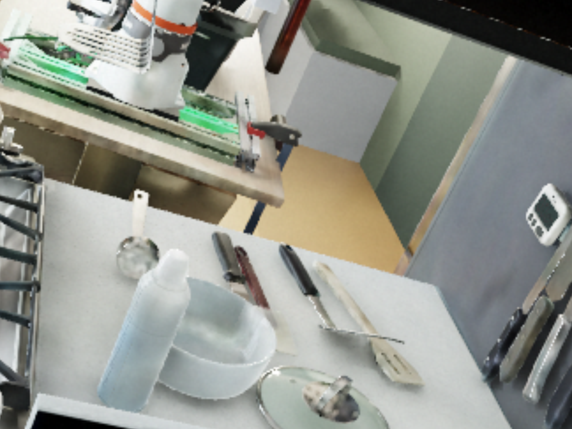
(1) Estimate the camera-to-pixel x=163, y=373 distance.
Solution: About 3.8 ft.
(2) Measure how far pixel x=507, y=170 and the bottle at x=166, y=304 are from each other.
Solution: Around 2.5 ft, point to point.
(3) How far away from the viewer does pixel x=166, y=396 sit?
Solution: Estimated at 3.8 ft.
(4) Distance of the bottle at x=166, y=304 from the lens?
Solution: I'd say 3.4 ft.
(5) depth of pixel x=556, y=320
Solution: 4.4 ft, roughly.
